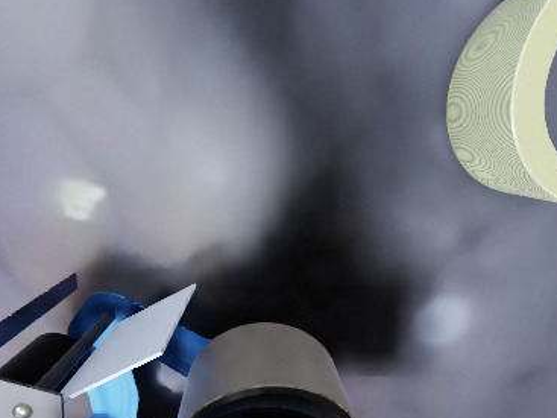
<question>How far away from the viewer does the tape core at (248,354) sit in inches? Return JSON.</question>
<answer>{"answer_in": 5.4}</answer>
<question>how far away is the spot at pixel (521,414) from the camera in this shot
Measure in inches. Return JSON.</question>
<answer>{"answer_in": 8.8}</answer>
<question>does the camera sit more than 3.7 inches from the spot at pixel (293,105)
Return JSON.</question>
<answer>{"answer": true}</answer>
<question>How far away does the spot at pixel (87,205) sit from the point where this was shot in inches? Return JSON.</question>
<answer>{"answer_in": 7.2}</answer>
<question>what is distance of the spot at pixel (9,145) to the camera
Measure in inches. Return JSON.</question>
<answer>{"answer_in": 6.9}</answer>
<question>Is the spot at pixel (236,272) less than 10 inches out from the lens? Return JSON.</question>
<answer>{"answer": true}</answer>
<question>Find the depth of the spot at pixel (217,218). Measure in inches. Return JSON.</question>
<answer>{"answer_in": 7.4}</answer>
